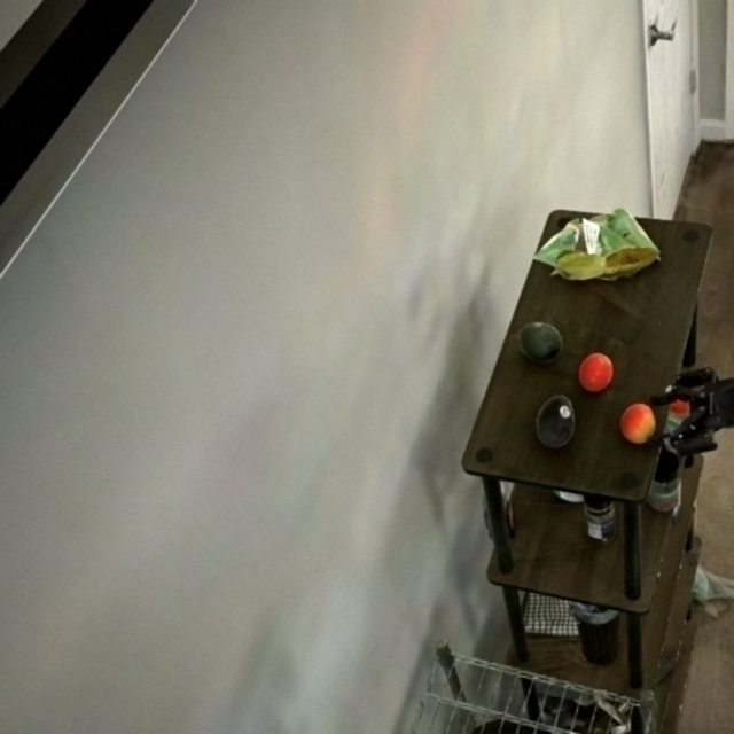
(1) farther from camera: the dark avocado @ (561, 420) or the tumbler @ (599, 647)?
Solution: The tumbler, I'd say.
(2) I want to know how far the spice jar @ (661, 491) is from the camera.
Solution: Roughly 2.15m from the viewpoint.
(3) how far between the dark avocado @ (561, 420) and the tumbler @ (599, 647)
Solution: roughly 0.68m
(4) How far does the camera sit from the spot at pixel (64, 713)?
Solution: Somewhere near 1.21m.
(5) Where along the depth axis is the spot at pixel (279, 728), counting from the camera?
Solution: About 1.70m.
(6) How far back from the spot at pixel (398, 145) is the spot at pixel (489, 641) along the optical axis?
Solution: 0.87m behind.
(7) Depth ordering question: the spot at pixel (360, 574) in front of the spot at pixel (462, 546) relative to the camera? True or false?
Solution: true
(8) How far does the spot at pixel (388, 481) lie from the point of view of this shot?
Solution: About 1.97m.
